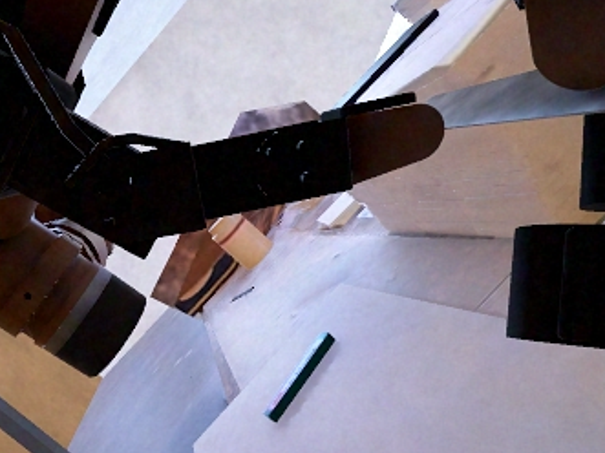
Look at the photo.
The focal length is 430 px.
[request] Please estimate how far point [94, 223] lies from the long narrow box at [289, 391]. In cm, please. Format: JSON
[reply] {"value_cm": 39.7}
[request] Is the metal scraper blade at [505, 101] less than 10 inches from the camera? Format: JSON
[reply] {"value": true}
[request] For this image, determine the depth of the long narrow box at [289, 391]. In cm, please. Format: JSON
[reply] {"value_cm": 45.6}
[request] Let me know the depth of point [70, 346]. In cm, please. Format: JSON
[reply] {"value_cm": 26.4}
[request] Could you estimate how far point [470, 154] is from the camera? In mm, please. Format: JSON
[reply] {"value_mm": 432}
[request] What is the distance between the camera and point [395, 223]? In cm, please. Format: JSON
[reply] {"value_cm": 64.8}
